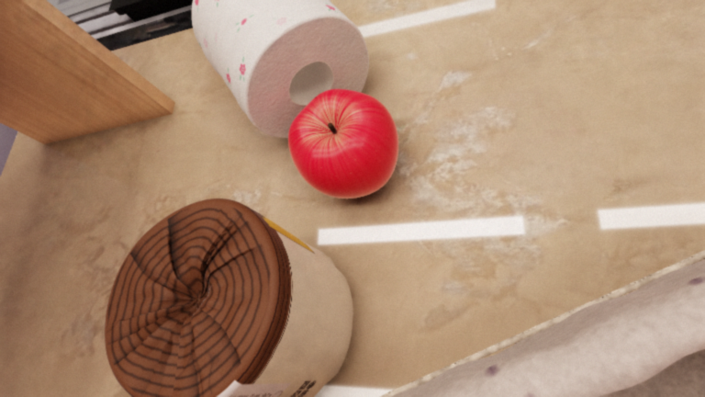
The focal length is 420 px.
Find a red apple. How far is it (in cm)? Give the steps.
Pixel: (341, 158)
Opposite edges: (288, 143), (398, 143)
Span in pixels = 398 - 288 = 110 px
Physical span ~ 7.7 cm
Depth = focal length * physical span / span in pixels = 420 * 7.7 / 110 = 29.4 cm
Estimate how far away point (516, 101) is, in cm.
32.1
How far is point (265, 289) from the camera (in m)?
0.209
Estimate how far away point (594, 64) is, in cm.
31.0
